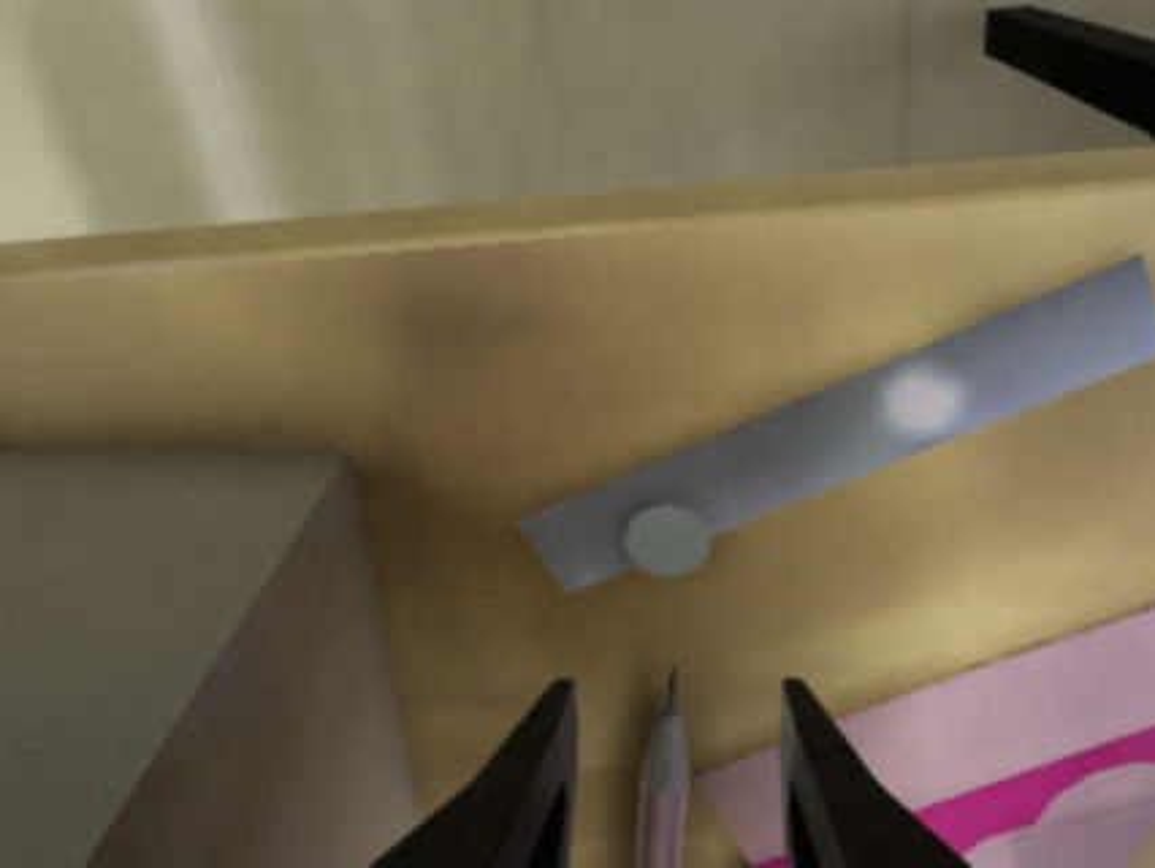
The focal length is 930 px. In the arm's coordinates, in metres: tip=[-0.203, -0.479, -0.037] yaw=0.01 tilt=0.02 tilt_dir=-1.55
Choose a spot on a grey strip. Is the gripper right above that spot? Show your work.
Grey strip: pixel (733, 486)
Where the gripper would land: (681, 562)
Offset right in the picture ≈ 0.009 m
Offset up in the picture ≈ 0.019 m
Picture right, in the arm's axes = (cos(yaw), sin(yaw)) = (cos(0.01), sin(0.01)) = (1.000, 0.010)
Picture up, in the arm's axes = (-sin(yaw), cos(yaw)) = (-0.010, 1.000)
Move = offset right · picture right + offset up · picture up = 0.009 · (1.000, 0.010) + 0.019 · (-0.010, 1.000) = (0.009, 0.019) m
New position = tip + move = (-0.203, -0.479) + (0.009, 0.019) = (-0.194, -0.460) m
Length of the move = √(0.009² + 0.019²) = 0.021 m
Lined up (within 0.02 m)? 0.021 ≥ 0.02, so no
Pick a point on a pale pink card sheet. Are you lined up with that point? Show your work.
Pale pink card sheet: pixel (996, 741)
Where the gripper would land: (681, 562)
Offset right in the picture ≈ 0.068 m
Offset up in the picture ≈ -0.047 m
Picture right, in the arm's axes = (cos(yaw), sin(yaw)) = (cos(0.01), sin(0.01)) = (1.000, 0.010)
Picture up, in the arm's axes = (-sin(yaw), cos(yaw)) = (-0.010, 1.000)
Move = offset right · picture right + offset up · picture up = 0.068 · (1.000, 0.010) + (-0.047) · (-0.010, 1.000) = (0.068, -0.046) m
New position = tip + move = (-0.203, -0.479) + (0.068, -0.046) = (-0.135, -0.525) m
Length of the move = √(0.068² + (-0.046)²) = 0.082 m
Lined up (within 0.02 m)? 0.082 ≥ 0.02, so no
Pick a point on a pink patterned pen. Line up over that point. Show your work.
Pink patterned pen: pixel (668, 766)
Where the gripper would land: (681, 562)
Offset right in the picture ≈ -0.003 m
Offset up in the picture ≈ -0.045 m
Picture right, in the arm's axes = (cos(yaw), sin(yaw)) = (cos(0.01), sin(0.01)) = (1.000, 0.010)
Picture up, in the arm's axes = (-sin(yaw), cos(yaw)) = (-0.010, 1.000)
Move = offset right · picture right + offset up · picture up = -0.003 · (1.000, 0.010) + (-0.045) · (-0.010, 1.000) = (-0.003, -0.045) m
New position = tip + move = (-0.203, -0.479) + (-0.003, -0.045) = (-0.206, -0.524) m
Length of the move = √((-0.003)² + (-0.045)²) = 0.045 m
Already lined up (within 0.02 m)? 0.045 ≥ 0.02, so no
